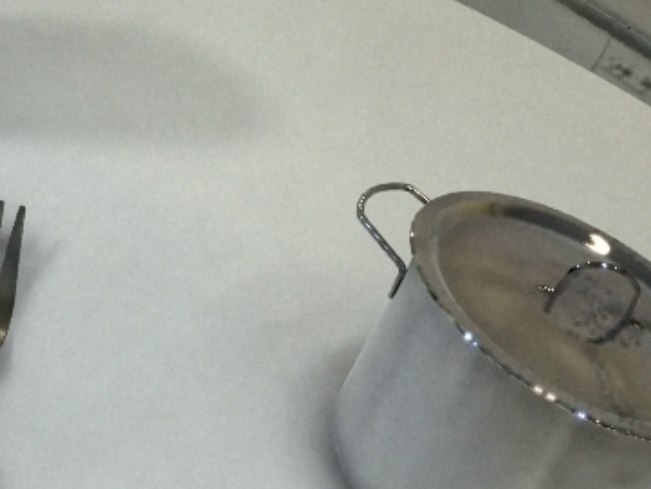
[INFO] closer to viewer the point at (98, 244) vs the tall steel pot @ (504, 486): tall steel pot @ (504, 486)
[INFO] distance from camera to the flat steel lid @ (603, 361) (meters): 0.265
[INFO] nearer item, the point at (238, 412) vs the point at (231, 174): point at (238, 412)
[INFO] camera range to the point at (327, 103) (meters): 0.496
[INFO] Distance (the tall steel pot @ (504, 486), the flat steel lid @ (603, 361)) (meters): 0.039
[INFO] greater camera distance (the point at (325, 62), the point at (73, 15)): point at (325, 62)
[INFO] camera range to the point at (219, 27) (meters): 0.518
